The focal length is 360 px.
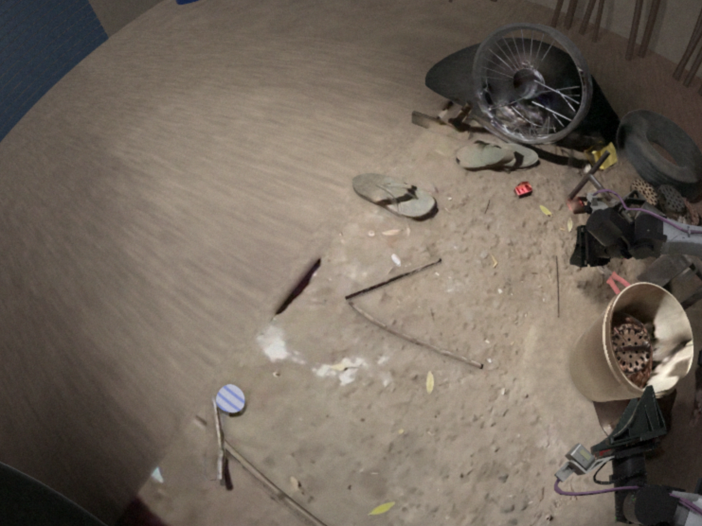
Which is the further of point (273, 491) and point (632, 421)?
point (273, 491)

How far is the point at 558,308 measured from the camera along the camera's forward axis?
0.871 m

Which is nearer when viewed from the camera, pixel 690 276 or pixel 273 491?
pixel 273 491

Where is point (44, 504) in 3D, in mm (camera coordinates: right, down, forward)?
(-666, 525, 455)

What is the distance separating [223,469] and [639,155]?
1637 millimetres

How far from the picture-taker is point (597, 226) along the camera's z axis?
2.030 feet

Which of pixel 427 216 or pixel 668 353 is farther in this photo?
pixel 427 216

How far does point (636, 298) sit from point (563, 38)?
2.632 ft

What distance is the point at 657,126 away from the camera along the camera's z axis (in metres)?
1.030

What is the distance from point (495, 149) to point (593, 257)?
526mm

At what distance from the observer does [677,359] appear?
1.860 feet

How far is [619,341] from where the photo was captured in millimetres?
649

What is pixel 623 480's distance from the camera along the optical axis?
364 millimetres

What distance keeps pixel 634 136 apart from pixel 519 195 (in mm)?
579

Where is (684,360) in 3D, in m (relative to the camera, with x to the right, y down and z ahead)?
(0.737, 0.215, 0.539)

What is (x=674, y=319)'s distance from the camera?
0.599 metres

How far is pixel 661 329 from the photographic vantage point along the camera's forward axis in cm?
64.3
